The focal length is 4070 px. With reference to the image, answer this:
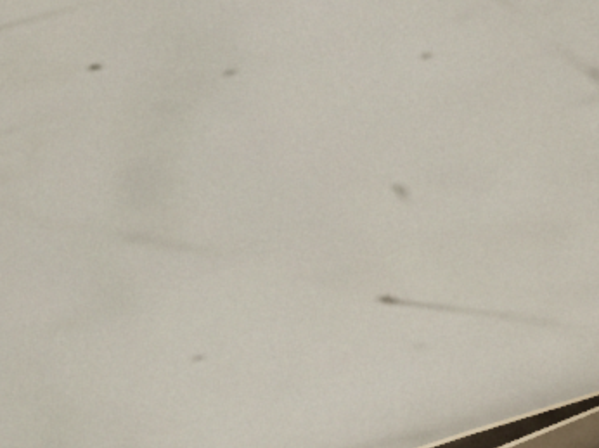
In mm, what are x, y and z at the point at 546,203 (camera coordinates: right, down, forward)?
(30, -3, 491)

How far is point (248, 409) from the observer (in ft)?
1.548

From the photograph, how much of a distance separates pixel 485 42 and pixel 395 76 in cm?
1.3

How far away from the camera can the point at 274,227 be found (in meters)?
0.489

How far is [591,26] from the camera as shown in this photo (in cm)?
51.0

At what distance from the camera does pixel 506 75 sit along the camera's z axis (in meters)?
0.505

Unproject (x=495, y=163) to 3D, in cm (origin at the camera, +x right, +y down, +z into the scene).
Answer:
(2.4, -0.7, 49.5)

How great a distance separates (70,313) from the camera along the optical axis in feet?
1.579

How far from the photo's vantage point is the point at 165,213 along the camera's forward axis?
1.611 feet

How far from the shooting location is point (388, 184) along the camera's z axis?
494mm

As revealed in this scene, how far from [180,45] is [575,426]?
0.265 ft

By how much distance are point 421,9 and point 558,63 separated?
1.9 cm

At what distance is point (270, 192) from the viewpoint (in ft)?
1.617

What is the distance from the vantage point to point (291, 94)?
19.80 inches

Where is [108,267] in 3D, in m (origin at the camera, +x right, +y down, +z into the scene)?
(-0.023, 0.005, 0.486)
